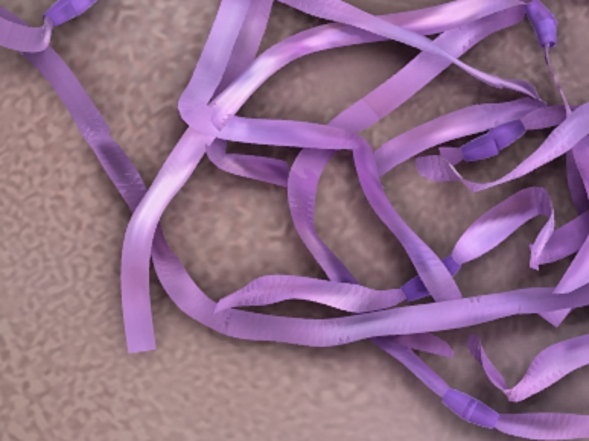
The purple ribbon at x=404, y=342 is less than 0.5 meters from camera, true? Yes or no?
no
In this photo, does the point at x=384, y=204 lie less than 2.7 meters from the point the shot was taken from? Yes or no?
yes
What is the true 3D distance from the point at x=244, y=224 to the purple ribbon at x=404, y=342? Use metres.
~0.07 meters
